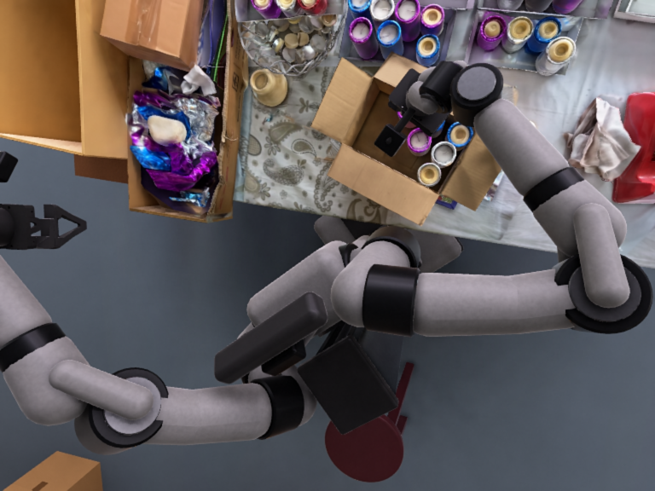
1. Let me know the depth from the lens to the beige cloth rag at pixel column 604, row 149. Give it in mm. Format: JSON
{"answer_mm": 745}
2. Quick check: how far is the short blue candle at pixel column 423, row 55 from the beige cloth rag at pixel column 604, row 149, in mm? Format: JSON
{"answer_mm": 427}
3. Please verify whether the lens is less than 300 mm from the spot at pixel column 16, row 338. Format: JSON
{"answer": false}
